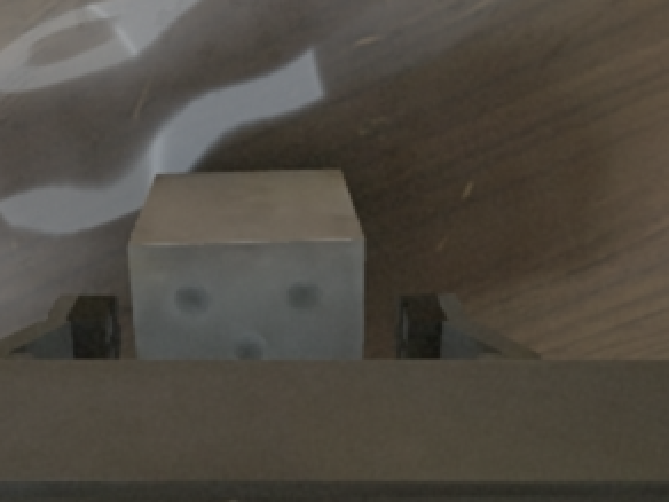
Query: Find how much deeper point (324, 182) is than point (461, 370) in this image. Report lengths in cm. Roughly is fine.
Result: Approximately 6 centimetres.
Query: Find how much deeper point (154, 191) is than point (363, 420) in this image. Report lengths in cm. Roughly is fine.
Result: Approximately 7 centimetres.
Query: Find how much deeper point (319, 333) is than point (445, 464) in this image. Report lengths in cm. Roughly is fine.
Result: Approximately 6 centimetres.
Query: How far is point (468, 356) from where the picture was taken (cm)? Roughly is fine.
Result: Approximately 19 centimetres.
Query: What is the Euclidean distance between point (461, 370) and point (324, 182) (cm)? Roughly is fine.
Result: Approximately 8 centimetres.
